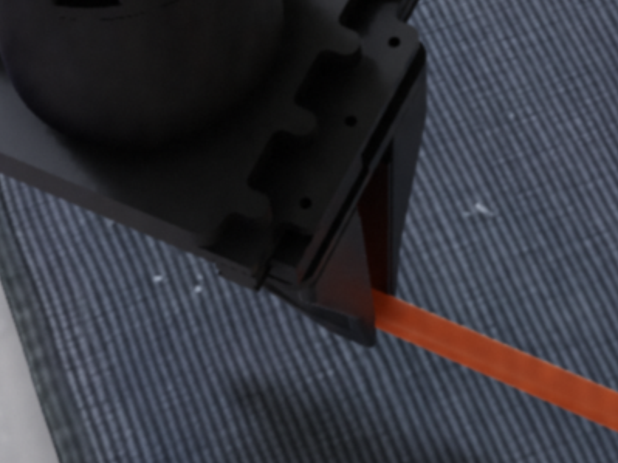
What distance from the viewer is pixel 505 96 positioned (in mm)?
531

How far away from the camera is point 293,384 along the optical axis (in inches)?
19.24

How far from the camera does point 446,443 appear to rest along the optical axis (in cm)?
47.9

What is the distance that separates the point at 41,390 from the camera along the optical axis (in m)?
0.490

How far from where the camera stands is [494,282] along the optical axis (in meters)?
0.502

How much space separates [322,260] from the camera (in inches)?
14.63

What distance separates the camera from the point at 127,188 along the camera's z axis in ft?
1.177

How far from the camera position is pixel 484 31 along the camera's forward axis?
21.33 inches

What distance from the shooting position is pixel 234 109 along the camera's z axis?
1.192ft
